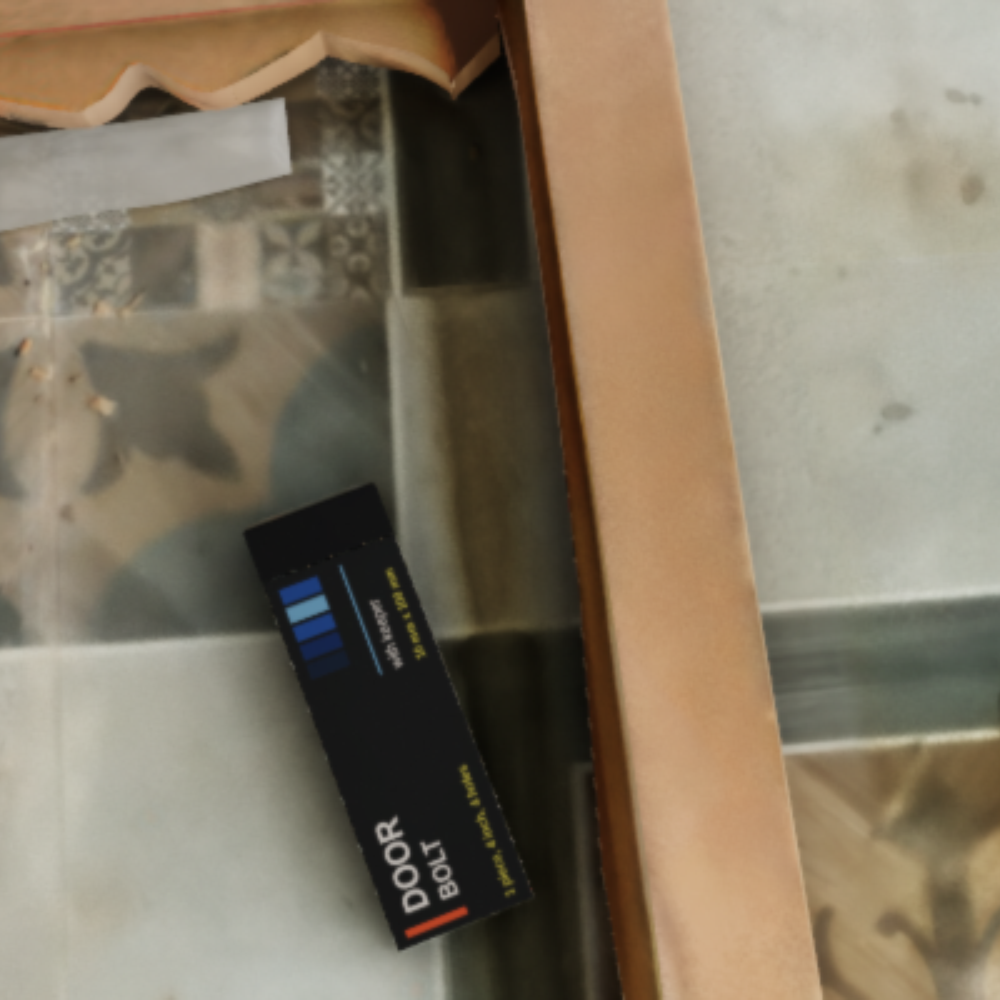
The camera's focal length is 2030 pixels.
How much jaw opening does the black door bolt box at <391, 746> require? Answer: 48mm
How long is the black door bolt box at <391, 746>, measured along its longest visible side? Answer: 154mm
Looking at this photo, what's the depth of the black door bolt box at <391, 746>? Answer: 683mm
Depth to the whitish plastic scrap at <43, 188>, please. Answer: 727mm
